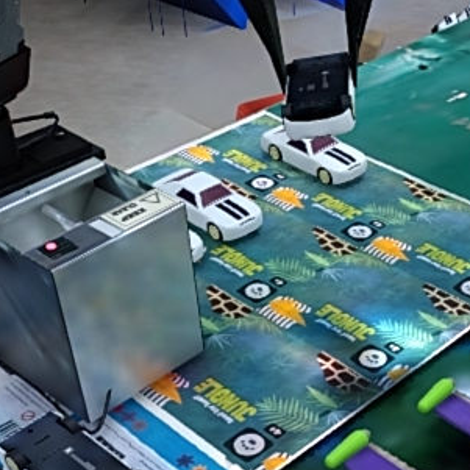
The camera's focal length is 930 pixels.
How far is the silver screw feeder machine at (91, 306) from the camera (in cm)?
71.1
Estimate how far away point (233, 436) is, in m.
0.719
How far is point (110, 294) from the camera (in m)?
0.679
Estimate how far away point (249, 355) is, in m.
0.794
